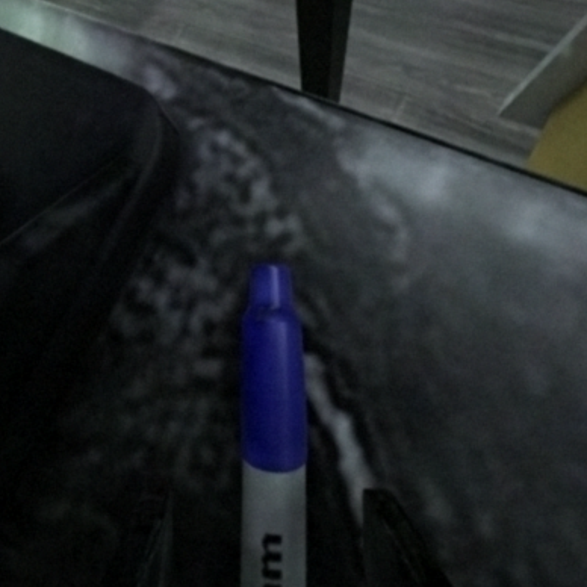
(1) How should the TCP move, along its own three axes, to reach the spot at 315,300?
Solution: Shift 1.9 cm right, 5.3 cm up and 2.9 cm forward.
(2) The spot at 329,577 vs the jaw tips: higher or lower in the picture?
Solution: In the picture, the spot at 329,577 appears lower than the jaw tips.
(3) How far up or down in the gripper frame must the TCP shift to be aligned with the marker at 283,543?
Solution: Roughly 1.1 cm down.
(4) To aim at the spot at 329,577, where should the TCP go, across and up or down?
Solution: Jog 2.0 cm right and 3.3 cm down.
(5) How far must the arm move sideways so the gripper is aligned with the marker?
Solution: My estimate is 0.5 cm right.
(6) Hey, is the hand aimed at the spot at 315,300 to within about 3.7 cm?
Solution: no
